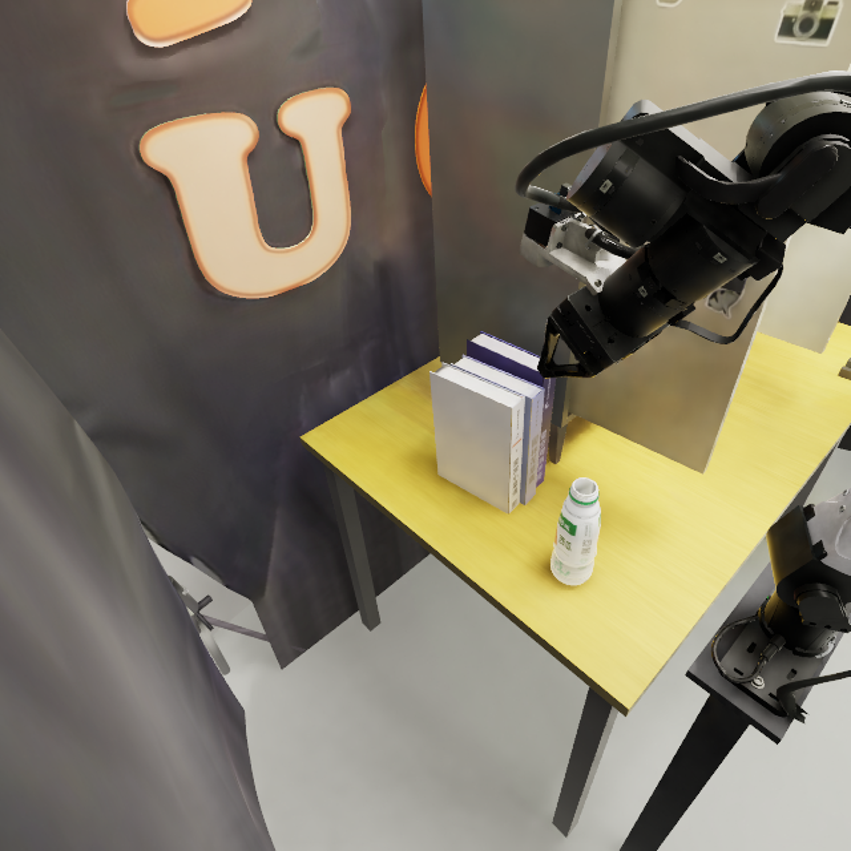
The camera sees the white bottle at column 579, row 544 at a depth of 834 mm.
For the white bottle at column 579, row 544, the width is 60 mm.
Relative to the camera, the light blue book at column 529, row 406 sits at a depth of 888 mm.
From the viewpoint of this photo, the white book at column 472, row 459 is 1004 mm away.
